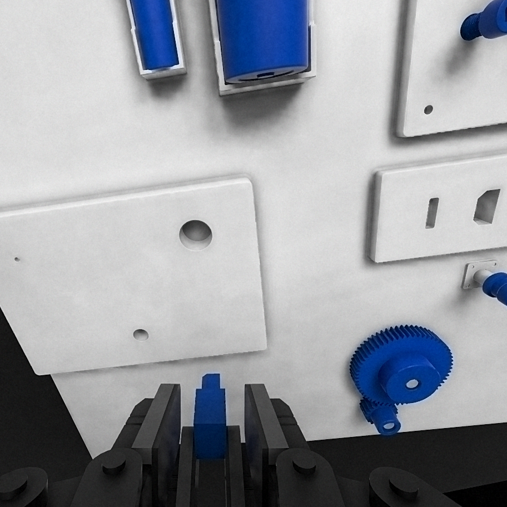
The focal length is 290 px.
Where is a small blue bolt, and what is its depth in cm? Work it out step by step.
Position in the image: (505, 15)
Endpoints: (491, 1), (505, 34)
Size in the image = √((505 − 491)² + (34 − 1)²) = 36 px
Physical size ≈ 1.4 cm
Depth = focal length × physical size / size in the image = 290 × 1.4 / 36 = 11.3 cm
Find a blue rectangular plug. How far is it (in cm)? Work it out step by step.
Position in the image: (209, 441)
Endpoints: (194, 416), (226, 416)
Size in the image = 226 − 194 = 32 px
Physical size ≈ 1.2 cm
Depth = focal length × physical size / size in the image = 290 × 1.2 / 32 = 10.9 cm
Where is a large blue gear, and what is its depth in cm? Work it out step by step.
Position in the image: (389, 366)
Endpoints: (356, 387), (444, 343)
Size in the image = √((444 − 356)² + (387 − 343)²) = 98 px
Physical size ≈ 6.1 cm
Depth = focal length × physical size / size in the image = 290 × 6.1 / 98 = 18.1 cm
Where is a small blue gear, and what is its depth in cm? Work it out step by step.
Position in the image: (374, 412)
Endpoints: (376, 428), (383, 402)
Size in the image = √((383 − 376)² + (428 − 402)²) = 27 px
Physical size ≈ 1.8 cm
Depth = focal length × physical size / size in the image = 290 × 1.8 / 27 = 19.3 cm
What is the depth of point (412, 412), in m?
0.224
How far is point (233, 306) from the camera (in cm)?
16.8
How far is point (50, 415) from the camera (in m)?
0.235
